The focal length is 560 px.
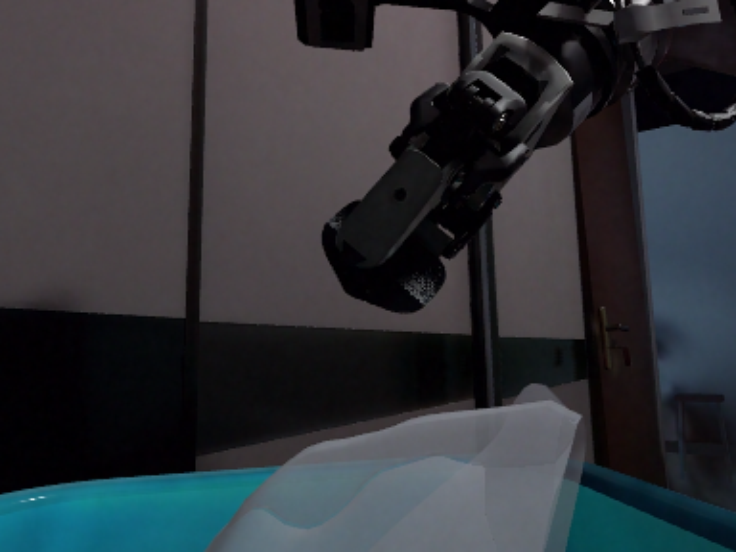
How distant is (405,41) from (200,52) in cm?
47.4

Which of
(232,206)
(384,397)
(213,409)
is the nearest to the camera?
(213,409)

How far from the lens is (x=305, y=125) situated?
62.3cm

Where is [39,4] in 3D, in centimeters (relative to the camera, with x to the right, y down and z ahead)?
(-19.7, -16.3, 34.8)

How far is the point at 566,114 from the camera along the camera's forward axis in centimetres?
24.7

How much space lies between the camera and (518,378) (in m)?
1.034

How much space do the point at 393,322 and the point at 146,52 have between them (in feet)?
1.454

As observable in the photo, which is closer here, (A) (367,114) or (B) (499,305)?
(A) (367,114)

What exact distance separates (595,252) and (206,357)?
1.385 meters

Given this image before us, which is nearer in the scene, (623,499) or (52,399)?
(623,499)

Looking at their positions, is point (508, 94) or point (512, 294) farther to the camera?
point (512, 294)

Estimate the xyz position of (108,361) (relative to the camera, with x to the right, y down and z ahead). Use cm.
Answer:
(-16.3, 5.4, 36.4)

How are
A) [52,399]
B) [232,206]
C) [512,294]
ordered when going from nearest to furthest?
1. [52,399]
2. [232,206]
3. [512,294]

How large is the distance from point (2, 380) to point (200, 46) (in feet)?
0.922

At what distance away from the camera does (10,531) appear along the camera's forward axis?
4.72 inches

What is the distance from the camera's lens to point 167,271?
40.6cm

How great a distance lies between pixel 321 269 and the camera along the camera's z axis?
0.622 metres

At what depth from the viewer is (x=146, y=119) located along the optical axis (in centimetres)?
40.3

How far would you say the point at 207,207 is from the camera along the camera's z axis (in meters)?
0.497

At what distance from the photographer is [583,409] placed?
142.9 cm

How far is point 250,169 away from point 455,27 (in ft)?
2.136

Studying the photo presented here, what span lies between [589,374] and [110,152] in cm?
141.0

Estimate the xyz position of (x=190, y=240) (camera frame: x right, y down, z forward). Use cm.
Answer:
(-13.1, -2.6, 42.5)
